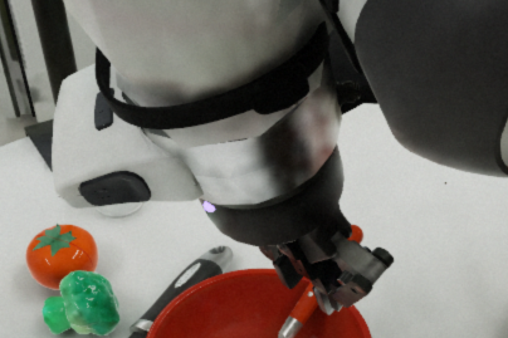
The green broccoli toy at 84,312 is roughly 58 millimetres across.
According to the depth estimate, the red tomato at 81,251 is 688 millimetres from the camera.
